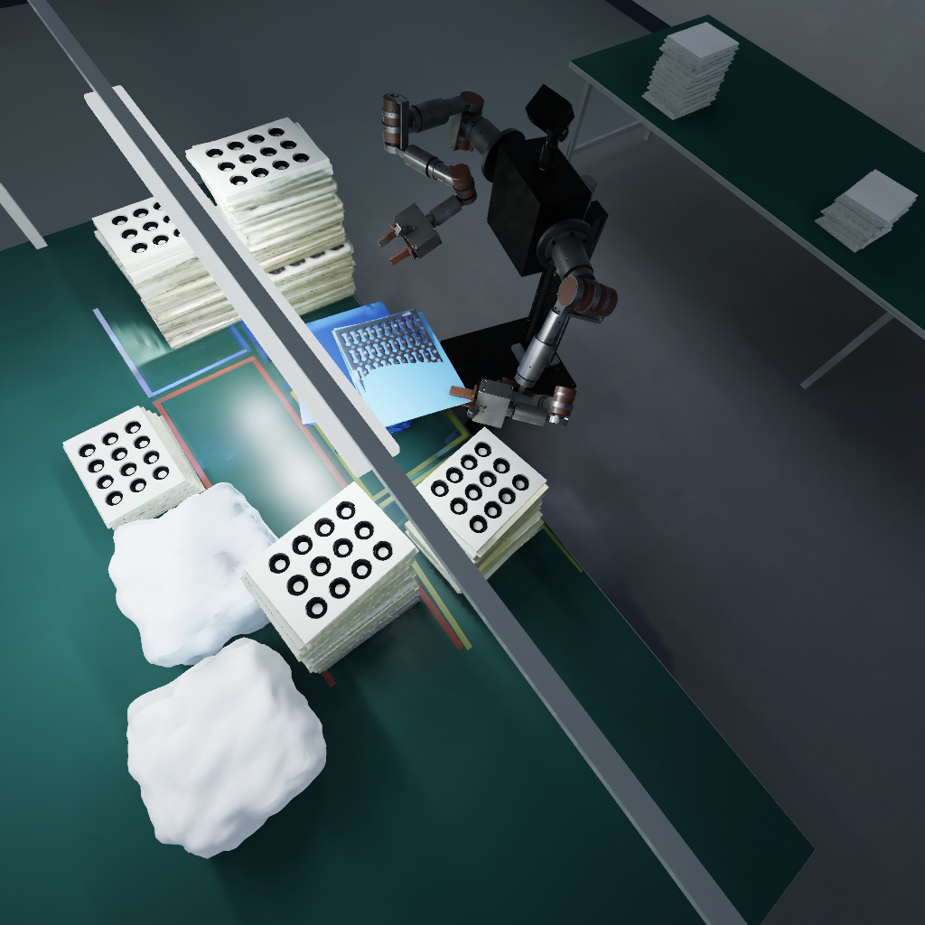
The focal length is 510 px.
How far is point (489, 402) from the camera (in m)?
1.31
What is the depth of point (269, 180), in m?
1.44
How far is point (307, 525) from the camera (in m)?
1.23
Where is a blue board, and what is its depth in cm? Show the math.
Position in the image: (394, 375)
Opposite edges: (355, 385), (442, 348)
Size in pixels = √((442 − 355)² + (385 − 348)²) = 95 px
True size ≈ 26.7 cm
Distance = focal length × true size / size in pixels = 510 × 26.7 / 95 = 143.3 cm
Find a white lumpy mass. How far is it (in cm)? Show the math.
Position in the image: (211, 731)
Opposite edges: (179, 676), (263, 823)
Size in pixels = √((263 − 179)² + (823 − 676)²) = 169 px
True size ≈ 40.5 cm
Distance = focal length × true size / size in pixels = 510 × 40.5 / 169 = 122.2 cm
